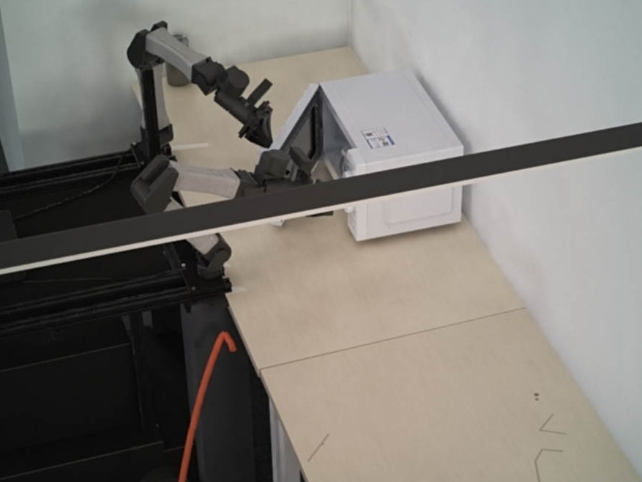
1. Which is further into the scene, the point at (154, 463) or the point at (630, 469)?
The point at (154, 463).
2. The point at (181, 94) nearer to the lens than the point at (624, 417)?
No.
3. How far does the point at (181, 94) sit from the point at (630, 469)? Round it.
About 199 cm.
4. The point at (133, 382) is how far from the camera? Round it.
About 436 cm.
